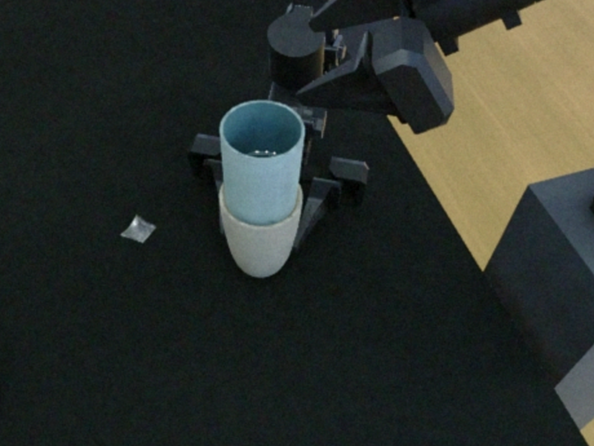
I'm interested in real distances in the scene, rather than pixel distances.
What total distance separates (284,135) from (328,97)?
152 mm

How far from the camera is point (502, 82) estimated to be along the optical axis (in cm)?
194.6

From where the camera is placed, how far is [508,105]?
6.186 ft

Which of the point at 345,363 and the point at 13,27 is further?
the point at 13,27

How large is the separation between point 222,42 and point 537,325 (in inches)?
21.91

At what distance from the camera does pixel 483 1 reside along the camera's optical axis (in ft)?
1.29

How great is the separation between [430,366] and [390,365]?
38 mm

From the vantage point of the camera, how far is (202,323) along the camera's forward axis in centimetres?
64.3

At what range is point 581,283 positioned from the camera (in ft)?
1.87

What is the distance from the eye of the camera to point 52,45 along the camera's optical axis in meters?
0.89

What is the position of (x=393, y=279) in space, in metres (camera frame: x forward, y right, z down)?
(0.686, 0.100, 0.059)

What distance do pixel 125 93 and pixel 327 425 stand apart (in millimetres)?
497

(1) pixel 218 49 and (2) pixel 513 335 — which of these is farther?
(1) pixel 218 49

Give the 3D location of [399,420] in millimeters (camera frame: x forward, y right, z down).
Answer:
(597, 92, 178)

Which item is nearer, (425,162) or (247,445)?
(247,445)

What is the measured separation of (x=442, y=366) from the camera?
0.63 m

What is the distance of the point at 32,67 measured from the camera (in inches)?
33.72

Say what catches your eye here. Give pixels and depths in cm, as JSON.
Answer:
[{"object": "pale teal cup", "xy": [271, 129], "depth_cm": 58.2}, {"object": "cream cup", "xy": [256, 255], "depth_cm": 62.2}]
